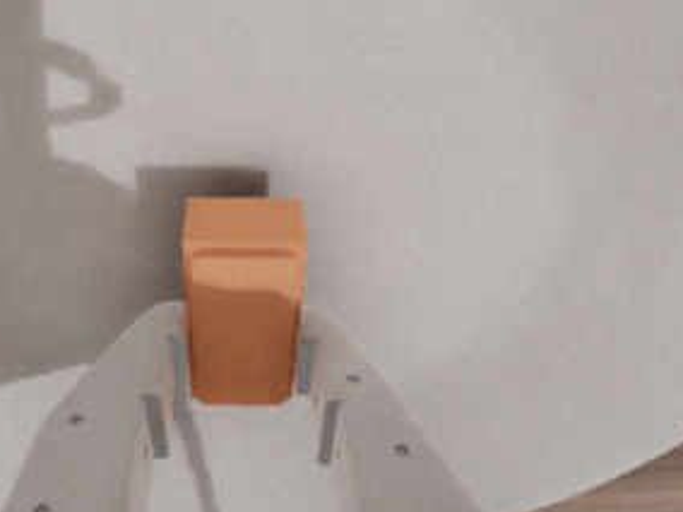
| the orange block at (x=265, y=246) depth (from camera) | 6.9 centimetres |
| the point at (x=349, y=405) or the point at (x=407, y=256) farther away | the point at (x=407, y=256) |
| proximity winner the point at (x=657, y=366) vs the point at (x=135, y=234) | the point at (x=135, y=234) |
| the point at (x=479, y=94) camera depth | 8.0 centimetres |
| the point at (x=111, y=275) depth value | 9.2 centimetres |
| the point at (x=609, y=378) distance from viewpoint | 11.7 centimetres |
